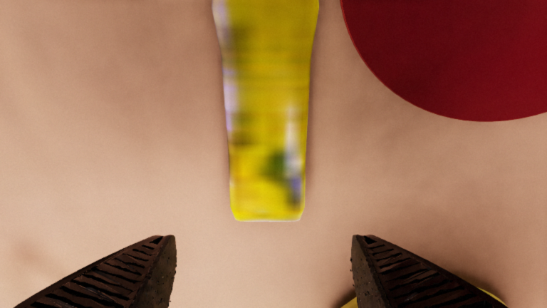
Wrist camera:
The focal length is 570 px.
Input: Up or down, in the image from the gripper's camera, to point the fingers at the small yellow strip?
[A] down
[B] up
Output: [B]
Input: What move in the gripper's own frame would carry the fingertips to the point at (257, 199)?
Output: left 0.1 inches, up 0.1 inches, forward 0.6 inches
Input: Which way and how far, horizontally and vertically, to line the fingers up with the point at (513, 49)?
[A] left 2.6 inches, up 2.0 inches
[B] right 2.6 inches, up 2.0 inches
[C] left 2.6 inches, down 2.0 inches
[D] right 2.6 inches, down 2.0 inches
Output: [B]
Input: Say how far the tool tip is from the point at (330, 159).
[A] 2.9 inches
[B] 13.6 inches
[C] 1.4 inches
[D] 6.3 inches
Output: [C]
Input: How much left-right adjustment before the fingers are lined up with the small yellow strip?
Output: left 0.1 inches
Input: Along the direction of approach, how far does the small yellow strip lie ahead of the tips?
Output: 0.4 inches
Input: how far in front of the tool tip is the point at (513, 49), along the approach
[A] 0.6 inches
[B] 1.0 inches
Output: [A]
